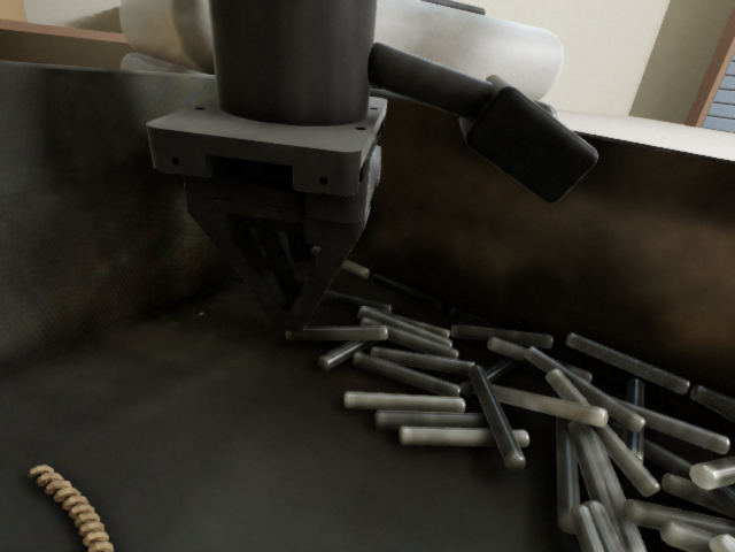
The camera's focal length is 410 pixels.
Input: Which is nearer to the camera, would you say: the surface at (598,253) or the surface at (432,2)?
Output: The surface at (598,253) is the nearer one.
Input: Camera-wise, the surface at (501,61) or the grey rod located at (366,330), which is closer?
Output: I'd say the grey rod located at (366,330).
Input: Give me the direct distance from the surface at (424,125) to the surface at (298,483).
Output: I'd say 19.5 centimetres.
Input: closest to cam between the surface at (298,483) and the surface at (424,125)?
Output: Should be the surface at (298,483).
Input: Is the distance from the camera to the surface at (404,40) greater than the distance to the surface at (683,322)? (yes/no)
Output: Yes
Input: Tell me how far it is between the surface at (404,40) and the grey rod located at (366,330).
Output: I'd say 31.1 centimetres.
